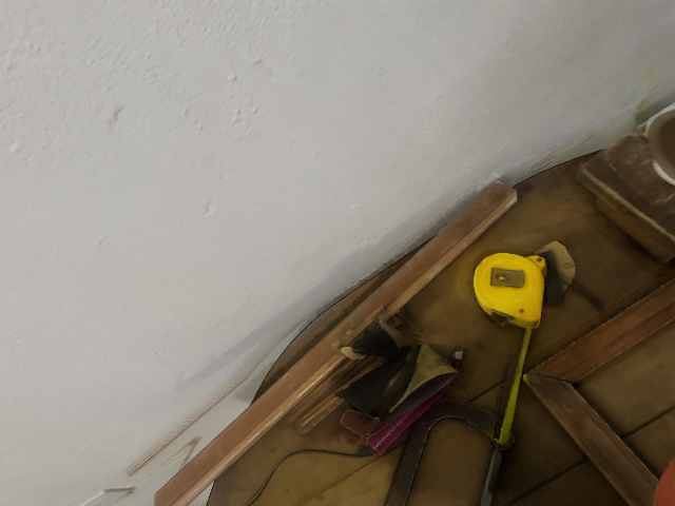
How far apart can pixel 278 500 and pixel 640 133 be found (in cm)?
68.9

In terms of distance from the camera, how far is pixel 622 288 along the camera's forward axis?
0.499 m

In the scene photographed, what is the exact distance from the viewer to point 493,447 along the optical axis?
47.2cm

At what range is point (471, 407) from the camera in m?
0.492

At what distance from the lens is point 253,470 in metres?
0.569

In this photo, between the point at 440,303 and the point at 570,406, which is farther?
the point at 440,303

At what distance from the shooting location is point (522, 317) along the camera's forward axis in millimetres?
489

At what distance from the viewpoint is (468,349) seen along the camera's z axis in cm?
53.5

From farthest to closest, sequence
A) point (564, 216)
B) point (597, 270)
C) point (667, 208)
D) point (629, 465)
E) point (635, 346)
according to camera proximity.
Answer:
point (564, 216) > point (597, 270) > point (635, 346) > point (667, 208) > point (629, 465)

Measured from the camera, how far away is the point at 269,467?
56.2 cm

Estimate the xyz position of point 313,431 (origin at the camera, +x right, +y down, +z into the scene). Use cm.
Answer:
(-3.5, 26.3, 56.2)

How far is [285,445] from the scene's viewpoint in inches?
22.38

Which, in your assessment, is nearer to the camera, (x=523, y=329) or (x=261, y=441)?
(x=523, y=329)

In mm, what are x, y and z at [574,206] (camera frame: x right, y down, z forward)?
(355, -70, 573)

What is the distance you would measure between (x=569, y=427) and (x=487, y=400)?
0.094 metres

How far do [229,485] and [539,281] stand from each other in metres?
0.532

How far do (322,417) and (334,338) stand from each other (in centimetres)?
12.0
